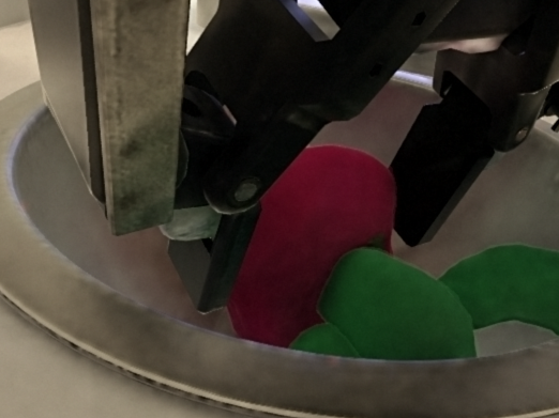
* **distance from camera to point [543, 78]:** 11.6cm
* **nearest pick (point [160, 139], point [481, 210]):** Point [160, 139]
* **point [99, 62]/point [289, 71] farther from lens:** Point [289, 71]
